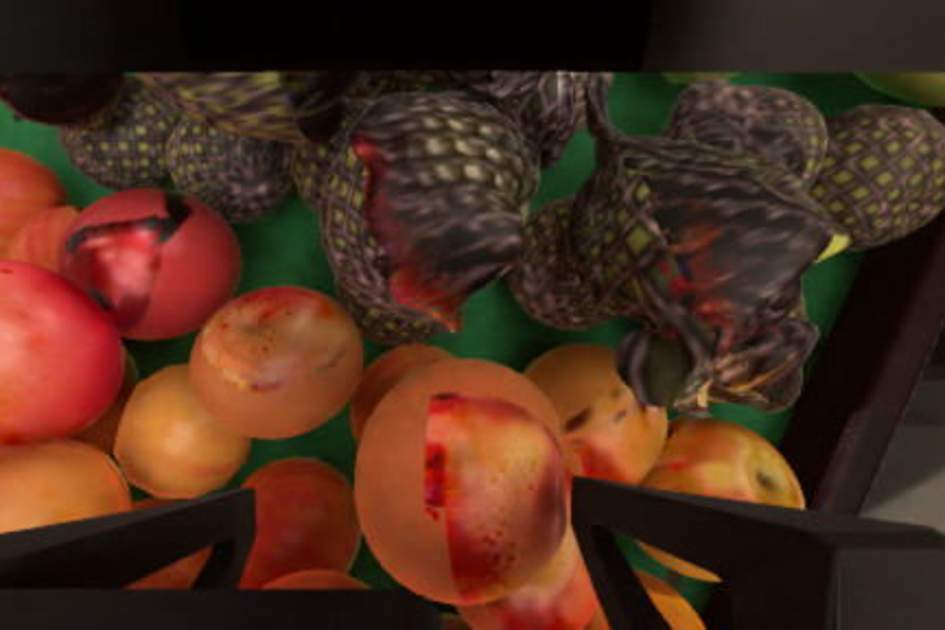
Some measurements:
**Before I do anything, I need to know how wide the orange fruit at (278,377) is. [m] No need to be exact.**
0.08 m

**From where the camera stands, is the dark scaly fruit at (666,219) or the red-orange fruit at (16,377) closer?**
The dark scaly fruit

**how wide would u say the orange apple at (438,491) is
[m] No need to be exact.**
0.06 m

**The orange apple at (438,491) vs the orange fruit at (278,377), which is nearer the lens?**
The orange apple

